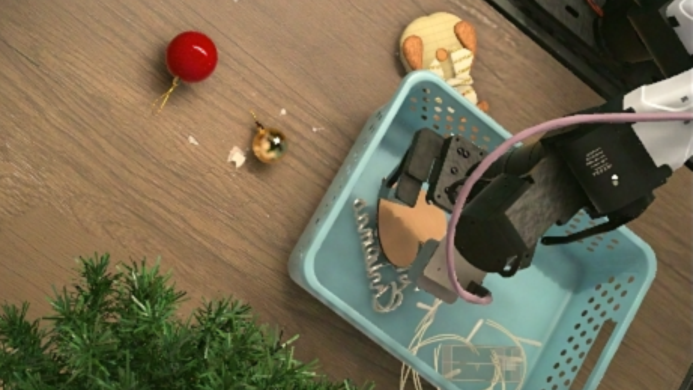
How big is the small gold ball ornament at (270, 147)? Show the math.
Real span ≈ 2.9 cm
Opposite edges: (268, 162), (273, 128)
Span in the image = √((273 − 268)² + (162 − 128)²) = 34 px
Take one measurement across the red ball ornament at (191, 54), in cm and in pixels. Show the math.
Real span ≈ 4.5 cm
Opposite edges: (191, 30), (191, 83)
Span in the image = 83 − 30 = 53 px
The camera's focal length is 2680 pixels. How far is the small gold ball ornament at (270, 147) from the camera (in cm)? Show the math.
Distance from the camera = focal length × real span / span in the image = 2680 × 2.9 / 34 = 228.6 cm
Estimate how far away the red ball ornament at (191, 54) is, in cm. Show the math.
Distance from the camera = focal length × real span / span in the image = 2680 × 4.5 / 53 = 227.5 cm
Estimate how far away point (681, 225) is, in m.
2.501
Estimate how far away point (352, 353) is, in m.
2.327
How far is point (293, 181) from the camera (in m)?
2.309
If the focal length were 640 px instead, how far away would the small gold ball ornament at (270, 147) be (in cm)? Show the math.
Distance from the camera = focal length × real span / span in the image = 640 × 2.9 / 34 = 54.6 cm
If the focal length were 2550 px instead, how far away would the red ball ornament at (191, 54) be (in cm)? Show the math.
Distance from the camera = focal length × real span / span in the image = 2550 × 4.5 / 53 = 216.5 cm
